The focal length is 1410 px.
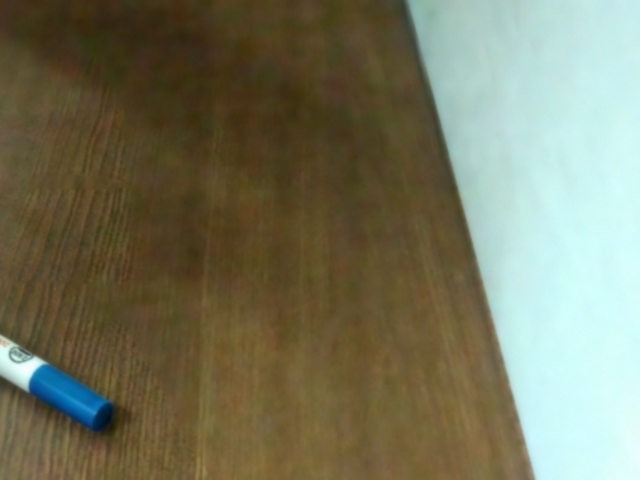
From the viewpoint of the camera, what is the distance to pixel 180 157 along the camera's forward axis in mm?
830

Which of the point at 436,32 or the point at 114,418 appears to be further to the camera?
the point at 436,32

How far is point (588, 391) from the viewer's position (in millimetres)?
550

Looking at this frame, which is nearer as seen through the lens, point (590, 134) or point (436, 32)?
point (590, 134)

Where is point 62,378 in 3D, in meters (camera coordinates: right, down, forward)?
(-0.113, 0.060, 0.612)

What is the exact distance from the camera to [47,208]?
0.764 m

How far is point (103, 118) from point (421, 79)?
22.7 centimetres

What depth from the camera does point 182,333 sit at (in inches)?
26.72

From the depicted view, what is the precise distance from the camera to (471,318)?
2.358 ft

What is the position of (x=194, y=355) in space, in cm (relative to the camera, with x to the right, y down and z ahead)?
(-5.9, 5.4, 66.5)

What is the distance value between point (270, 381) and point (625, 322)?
19.6 centimetres

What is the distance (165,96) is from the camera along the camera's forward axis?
0.897 m

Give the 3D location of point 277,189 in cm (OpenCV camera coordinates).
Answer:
(-2.4, -2.9, 81.0)

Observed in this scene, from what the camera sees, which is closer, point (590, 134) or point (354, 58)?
point (590, 134)

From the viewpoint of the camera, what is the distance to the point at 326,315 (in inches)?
27.79

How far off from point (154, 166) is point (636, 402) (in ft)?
1.294

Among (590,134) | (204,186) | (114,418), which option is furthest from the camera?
(204,186)

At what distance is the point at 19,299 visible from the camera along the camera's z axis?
0.687 metres

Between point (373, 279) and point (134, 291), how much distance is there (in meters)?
0.126

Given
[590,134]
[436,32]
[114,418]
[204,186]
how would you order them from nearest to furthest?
[590,134] → [114,418] → [204,186] → [436,32]

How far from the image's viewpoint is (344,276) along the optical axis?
0.739 m

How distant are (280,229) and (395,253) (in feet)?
0.209

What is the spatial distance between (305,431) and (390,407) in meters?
0.045
